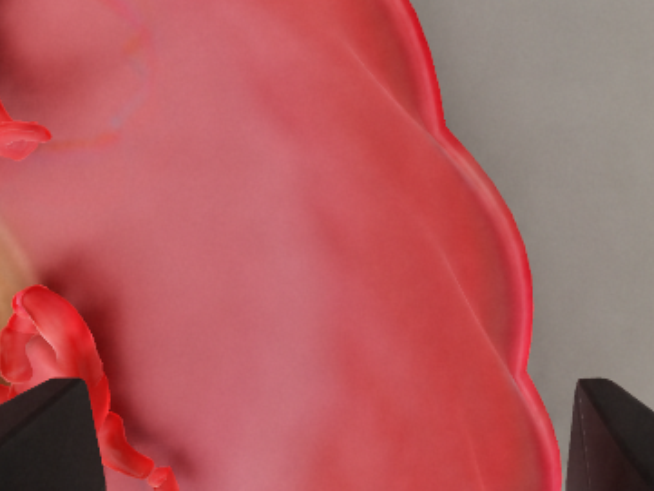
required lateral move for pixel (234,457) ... left
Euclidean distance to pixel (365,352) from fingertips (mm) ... 83
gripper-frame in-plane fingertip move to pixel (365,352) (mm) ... left: 1 and down: 42
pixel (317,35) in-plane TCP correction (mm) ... left: 6 and up: 18
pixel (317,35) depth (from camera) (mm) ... 132
